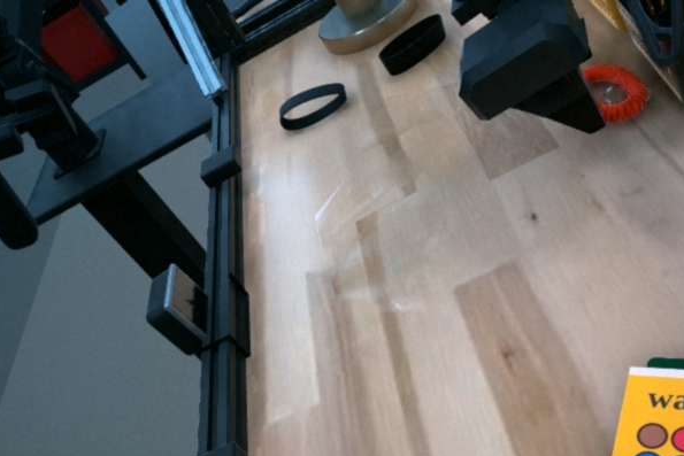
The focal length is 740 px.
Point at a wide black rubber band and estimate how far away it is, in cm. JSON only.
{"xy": [304, 122], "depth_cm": 63.3}
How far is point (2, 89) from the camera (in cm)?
76.1
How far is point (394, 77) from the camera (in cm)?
61.6
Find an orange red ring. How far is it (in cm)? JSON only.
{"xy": [591, 74], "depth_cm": 47.0}
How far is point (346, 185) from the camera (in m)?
0.534
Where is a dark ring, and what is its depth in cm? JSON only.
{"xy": [396, 51], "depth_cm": 62.7}
